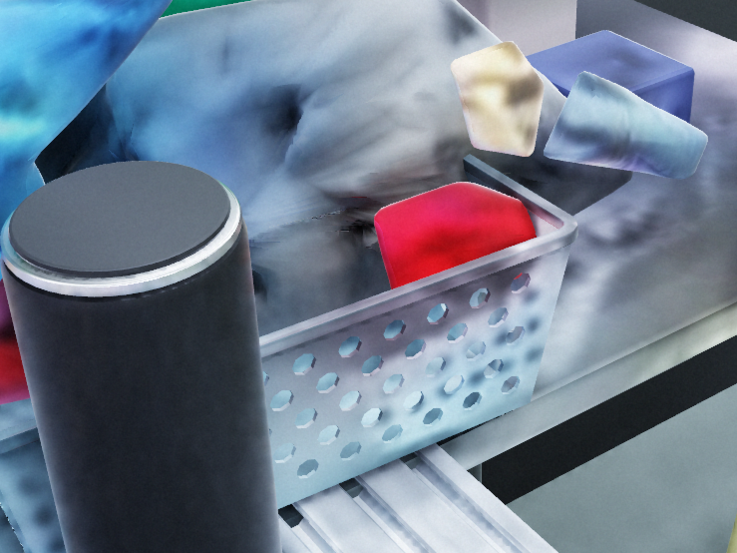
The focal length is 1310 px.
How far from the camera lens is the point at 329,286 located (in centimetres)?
59.0

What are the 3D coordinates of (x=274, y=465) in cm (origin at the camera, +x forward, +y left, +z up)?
(52.0, 3.7, -7.5)

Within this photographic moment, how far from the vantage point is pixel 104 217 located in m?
0.37

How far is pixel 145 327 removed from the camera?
1.173ft

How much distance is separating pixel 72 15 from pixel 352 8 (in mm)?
156

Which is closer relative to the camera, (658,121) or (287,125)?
(287,125)

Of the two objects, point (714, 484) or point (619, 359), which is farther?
point (714, 484)

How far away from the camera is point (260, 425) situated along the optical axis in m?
0.41

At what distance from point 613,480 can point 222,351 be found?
1.35 m

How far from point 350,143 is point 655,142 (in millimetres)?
171

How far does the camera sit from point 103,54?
1.424 ft

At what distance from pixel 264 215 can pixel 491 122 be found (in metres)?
0.10

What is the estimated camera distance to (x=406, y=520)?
0.54m

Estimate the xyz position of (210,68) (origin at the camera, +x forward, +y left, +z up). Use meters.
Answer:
(0.518, 0.062, 0.082)

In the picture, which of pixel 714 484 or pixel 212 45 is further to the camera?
pixel 714 484

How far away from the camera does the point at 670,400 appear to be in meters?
1.74

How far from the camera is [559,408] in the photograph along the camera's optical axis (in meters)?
0.62

